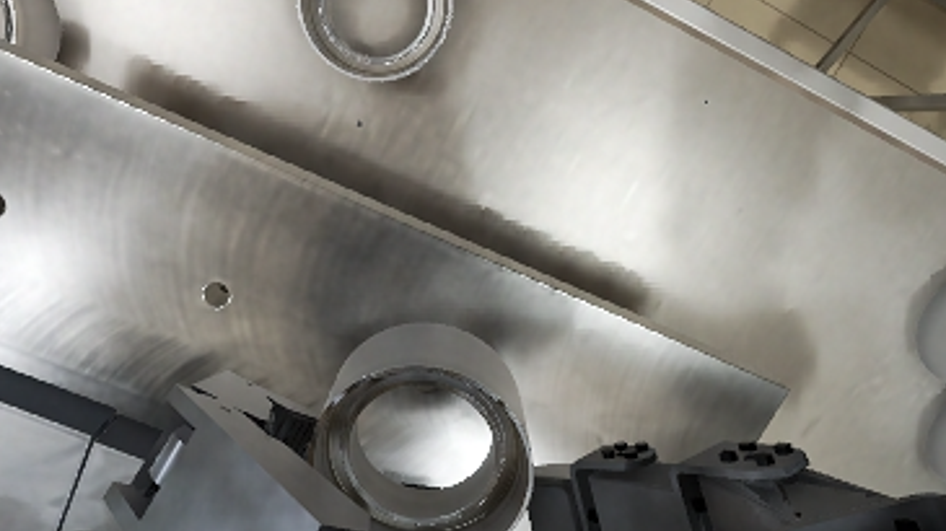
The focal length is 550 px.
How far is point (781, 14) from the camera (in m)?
1.04
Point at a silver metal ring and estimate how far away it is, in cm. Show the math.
Location: (460, 529)
Edges: (332, 386), (531, 495)
Apparent size = sqrt((531 - 332)^2 + (495 - 386)^2) = 227 px
Actual size ≈ 7.0 cm
Depth = focal length * actual size / apparent size = 550 * 7.0 / 227 = 17.0 cm
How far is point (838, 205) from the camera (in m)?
0.30
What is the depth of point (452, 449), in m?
0.23
